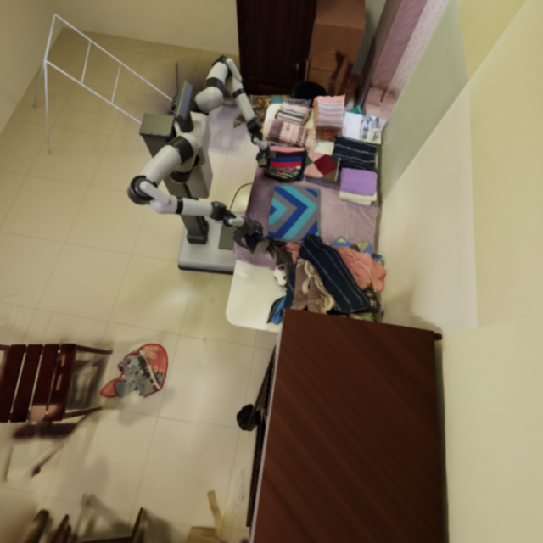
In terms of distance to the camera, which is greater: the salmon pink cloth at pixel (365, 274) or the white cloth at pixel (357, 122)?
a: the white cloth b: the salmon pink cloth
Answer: a
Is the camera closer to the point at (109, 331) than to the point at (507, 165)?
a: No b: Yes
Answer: a
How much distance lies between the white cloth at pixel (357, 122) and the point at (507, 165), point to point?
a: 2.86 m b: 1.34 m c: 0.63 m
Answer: b
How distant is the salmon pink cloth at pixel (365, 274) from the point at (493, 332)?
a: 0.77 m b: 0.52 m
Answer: a
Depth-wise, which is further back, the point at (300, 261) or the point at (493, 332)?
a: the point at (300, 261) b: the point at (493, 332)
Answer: a
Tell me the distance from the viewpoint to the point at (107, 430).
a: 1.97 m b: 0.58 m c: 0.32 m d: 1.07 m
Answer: a
